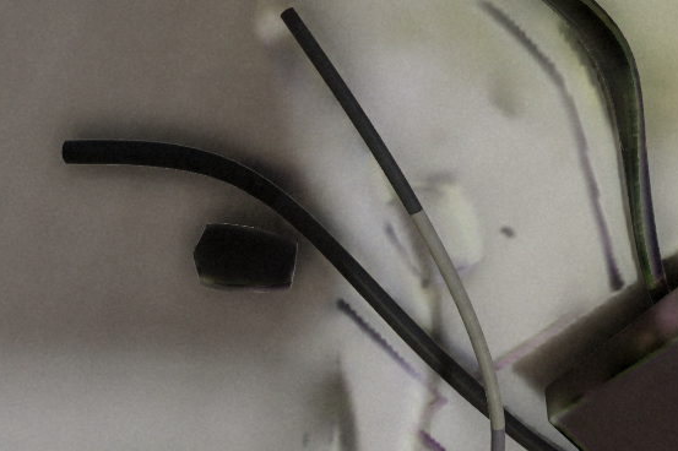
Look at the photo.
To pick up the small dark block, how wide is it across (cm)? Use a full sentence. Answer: The real width of the small dark block is roughly 1.9 cm.
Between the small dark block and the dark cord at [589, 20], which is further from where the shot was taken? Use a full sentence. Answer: Between the dark cord at [589, 20] and the small dark block, the object deeper in the scene is the small dark block.
